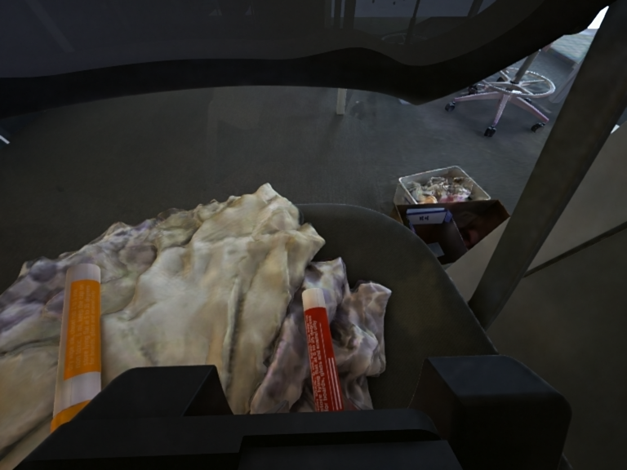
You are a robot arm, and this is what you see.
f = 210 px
Query: fingertips to the spot at (x=584, y=256), full move in tool frame pls
Measure in cm.
Result: 37.7 right / 3.9 up / 17.3 forward
Query: sideways and vertical correction to aim the gripper at the spot at (x=190, y=322) (cm)?
Result: 9.3 left / 3.3 up
Query: In the gripper's frame, what is the left/right and up/down move toward the spot at (x=532, y=255) (cm)?
Result: 17.7 right / 7.7 up
Query: Along the approach axis only, how far from the fingertips to the spot at (x=532, y=255) (cm)? Leave out the unit.
Result: 5.8
Query: How far should I advance the hand so its fingertips are level with the spot at (x=190, y=322) (cm)? Leave out the unit.
Result: 3.7
